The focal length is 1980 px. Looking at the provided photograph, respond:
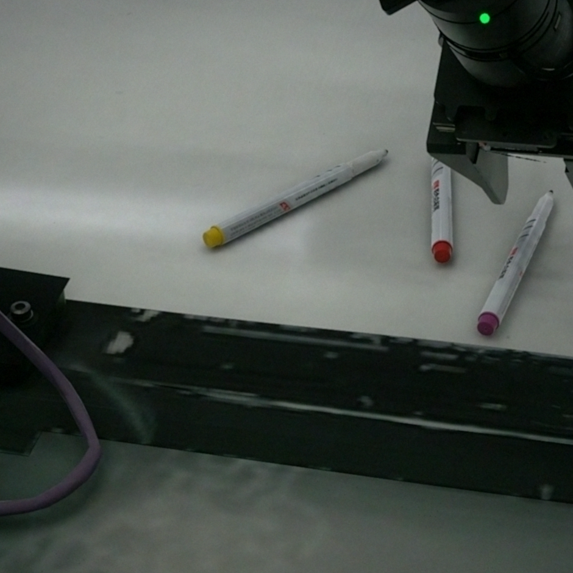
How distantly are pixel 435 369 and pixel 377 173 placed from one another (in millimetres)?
193

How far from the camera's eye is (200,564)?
0.845 metres

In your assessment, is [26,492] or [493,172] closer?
[26,492]

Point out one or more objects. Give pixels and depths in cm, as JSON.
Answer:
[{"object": "pen", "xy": [512, 275], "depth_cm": 101.2}]

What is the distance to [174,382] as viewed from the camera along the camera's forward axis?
0.954 metres

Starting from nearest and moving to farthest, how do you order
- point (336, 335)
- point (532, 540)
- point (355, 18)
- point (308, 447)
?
point (532, 540), point (308, 447), point (336, 335), point (355, 18)

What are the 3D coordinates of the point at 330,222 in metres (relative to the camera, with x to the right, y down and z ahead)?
(0.024, -0.035, 1.077)

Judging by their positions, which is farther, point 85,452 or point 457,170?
point 457,170

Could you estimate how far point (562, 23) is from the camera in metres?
0.904

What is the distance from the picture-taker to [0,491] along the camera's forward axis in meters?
0.889

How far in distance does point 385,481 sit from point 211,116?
356 mm

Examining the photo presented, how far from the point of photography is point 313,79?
1.205 metres

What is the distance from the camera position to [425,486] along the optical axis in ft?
2.890

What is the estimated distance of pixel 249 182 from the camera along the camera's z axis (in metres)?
1.113

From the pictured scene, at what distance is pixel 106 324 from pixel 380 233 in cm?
16.5

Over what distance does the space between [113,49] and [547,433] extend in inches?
18.13

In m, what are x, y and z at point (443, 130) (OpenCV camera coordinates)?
(0.076, -0.076, 0.960)

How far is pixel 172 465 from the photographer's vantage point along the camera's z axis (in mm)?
900
